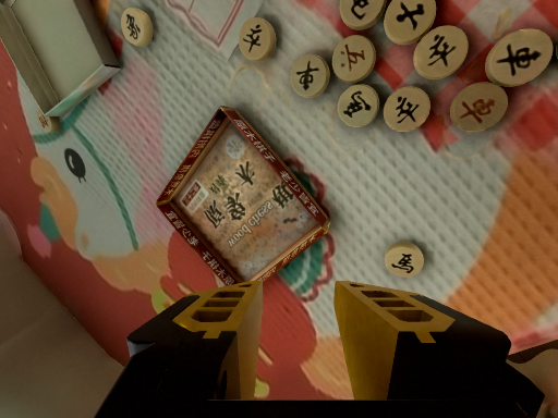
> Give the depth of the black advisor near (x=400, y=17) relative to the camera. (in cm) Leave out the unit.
15.1
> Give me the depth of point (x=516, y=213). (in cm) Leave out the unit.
17.0
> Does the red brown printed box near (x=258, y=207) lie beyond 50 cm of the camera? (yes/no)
No
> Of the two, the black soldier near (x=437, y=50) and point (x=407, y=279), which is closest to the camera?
black soldier near (x=437, y=50)
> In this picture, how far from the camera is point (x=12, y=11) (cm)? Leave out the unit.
27.9
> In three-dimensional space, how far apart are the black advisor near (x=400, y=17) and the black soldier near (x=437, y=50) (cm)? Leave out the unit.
2.8
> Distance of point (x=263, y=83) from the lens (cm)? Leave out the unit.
20.5
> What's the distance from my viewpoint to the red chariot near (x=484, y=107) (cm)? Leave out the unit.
15.0
